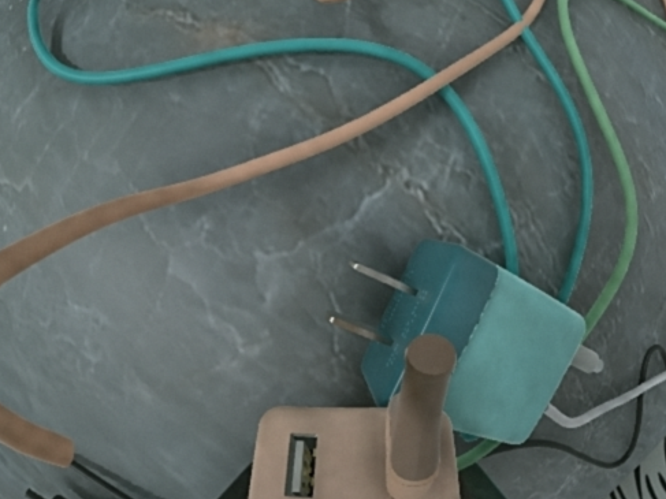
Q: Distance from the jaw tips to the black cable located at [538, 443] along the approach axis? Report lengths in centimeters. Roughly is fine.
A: Around 2 centimeters
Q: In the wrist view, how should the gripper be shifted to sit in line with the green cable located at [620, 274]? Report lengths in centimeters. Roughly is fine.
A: Right by 7 centimeters, up by 6 centimeters
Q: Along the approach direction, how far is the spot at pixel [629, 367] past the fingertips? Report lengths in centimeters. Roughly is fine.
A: Around 4 centimeters
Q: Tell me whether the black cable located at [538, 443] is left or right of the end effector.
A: Right
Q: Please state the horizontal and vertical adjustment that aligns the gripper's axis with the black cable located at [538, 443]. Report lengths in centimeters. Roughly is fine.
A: Right by 7 centimeters, down by 1 centimeter
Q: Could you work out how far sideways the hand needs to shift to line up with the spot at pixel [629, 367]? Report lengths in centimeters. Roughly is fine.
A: Right by 11 centimeters
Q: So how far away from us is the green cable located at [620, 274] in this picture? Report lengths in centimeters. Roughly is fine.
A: Around 8 centimeters
